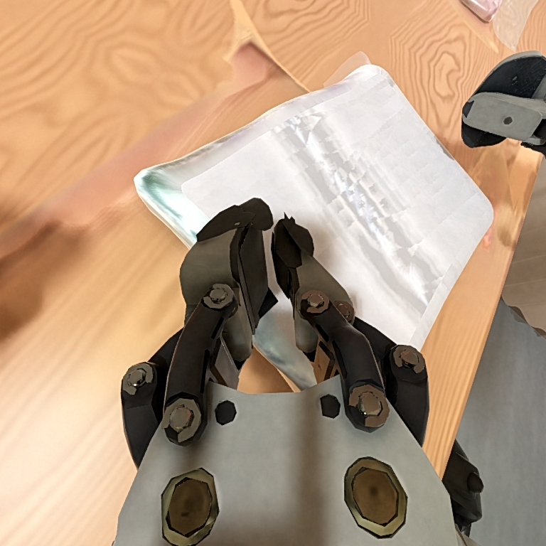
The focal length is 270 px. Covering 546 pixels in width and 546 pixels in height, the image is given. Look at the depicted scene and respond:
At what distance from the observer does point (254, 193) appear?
18.6 cm

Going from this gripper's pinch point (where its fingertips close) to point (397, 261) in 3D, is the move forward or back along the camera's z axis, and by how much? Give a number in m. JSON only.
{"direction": "forward", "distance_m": 0.081}

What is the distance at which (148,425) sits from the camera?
71mm

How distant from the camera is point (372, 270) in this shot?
204 millimetres

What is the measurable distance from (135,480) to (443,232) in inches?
10.21

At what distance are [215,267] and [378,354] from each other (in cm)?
5.9

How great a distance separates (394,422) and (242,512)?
0.039m

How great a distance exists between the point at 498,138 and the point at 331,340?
249 millimetres

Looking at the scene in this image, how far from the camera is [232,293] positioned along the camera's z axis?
0.264ft

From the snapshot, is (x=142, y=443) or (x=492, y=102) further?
(x=492, y=102)

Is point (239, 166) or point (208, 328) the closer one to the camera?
point (208, 328)

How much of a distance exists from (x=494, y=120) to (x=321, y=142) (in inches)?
4.72

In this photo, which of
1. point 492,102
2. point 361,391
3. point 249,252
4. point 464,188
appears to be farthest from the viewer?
point 464,188

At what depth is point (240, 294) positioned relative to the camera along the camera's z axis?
90 mm

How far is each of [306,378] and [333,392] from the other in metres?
0.103

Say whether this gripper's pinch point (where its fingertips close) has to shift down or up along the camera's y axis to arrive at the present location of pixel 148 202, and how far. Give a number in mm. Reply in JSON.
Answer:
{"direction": "up", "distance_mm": 26}

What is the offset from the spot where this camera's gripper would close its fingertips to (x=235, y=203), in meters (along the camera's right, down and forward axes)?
(-0.024, -0.026, 0.050)

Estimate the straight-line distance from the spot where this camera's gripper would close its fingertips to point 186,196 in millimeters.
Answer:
75

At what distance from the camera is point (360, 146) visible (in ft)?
0.746

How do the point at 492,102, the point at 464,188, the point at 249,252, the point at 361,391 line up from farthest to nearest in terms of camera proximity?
the point at 464,188, the point at 492,102, the point at 249,252, the point at 361,391

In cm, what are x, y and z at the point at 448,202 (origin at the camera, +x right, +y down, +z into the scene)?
(15.7, -6.3, 24.0)

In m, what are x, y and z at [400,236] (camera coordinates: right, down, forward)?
(0.104, -0.030, 0.220)

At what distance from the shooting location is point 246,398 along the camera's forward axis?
0.225ft

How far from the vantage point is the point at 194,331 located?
0.236 ft

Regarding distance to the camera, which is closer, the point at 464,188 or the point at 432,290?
the point at 432,290

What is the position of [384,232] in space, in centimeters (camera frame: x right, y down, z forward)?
(9.0, -3.2, 21.7)

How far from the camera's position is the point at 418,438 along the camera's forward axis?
0.221 feet
